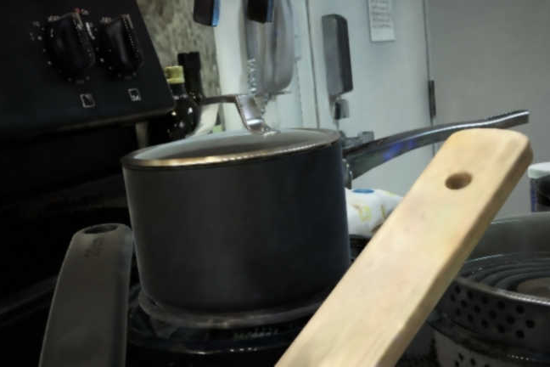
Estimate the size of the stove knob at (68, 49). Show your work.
True span ≈ 5.6 cm
Edges: (57, 18), (79, 76)
Apparent span = √((79 - 57)² + (76 - 18)²) = 62 px
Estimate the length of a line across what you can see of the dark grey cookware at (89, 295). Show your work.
True span ≈ 2.9 cm
Edges: (54, 293), (128, 298)
Apparent span = √((128 - 54)² + (298 - 293)²) = 74 px
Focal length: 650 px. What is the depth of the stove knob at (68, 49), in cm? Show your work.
Distance from the camera = focal length · true span / apparent span = 650 · 5.6 / 62 = 58.7 cm
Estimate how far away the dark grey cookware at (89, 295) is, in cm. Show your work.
Distance from the camera = focal length · true span / apparent span = 650 · 2.9 / 74 = 25.5 cm
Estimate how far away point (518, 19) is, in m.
2.12
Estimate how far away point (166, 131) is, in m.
0.78
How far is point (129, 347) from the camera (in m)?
0.46
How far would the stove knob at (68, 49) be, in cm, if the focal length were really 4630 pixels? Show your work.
Distance from the camera = focal length · true span / apparent span = 4630 · 5.6 / 62 = 418.2 cm
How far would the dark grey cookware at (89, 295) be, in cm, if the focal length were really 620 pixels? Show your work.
Distance from the camera = focal length · true span / apparent span = 620 · 2.9 / 74 = 24.3 cm
